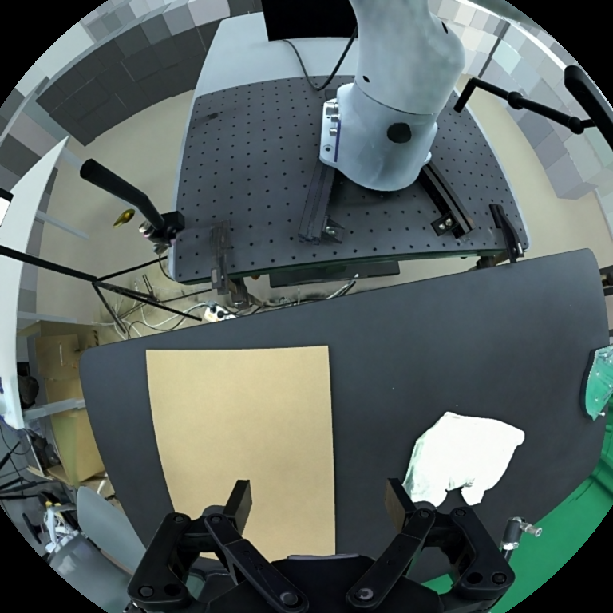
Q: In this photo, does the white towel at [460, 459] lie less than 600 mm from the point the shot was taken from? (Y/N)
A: Y
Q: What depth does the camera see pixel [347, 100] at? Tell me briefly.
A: Around 247 mm.
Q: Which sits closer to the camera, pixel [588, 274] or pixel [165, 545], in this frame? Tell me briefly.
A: The closer one is pixel [165, 545].
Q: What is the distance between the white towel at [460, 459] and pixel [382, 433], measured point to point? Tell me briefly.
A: approx 145 mm
